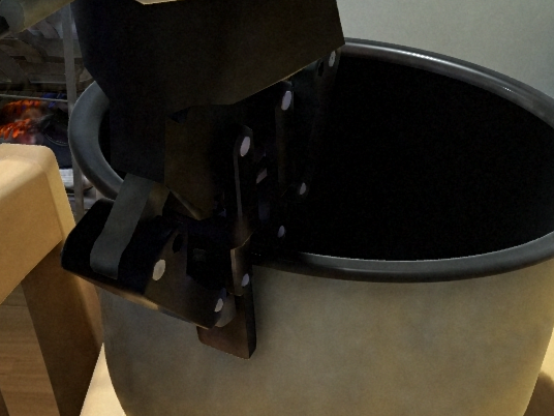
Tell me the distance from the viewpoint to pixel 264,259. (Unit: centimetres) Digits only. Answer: 29.9
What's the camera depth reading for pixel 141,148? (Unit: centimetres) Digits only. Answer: 23.9
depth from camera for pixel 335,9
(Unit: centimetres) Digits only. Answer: 23.7
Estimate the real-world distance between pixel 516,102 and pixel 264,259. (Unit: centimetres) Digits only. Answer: 21.3
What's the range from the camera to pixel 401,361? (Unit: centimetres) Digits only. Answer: 33.0
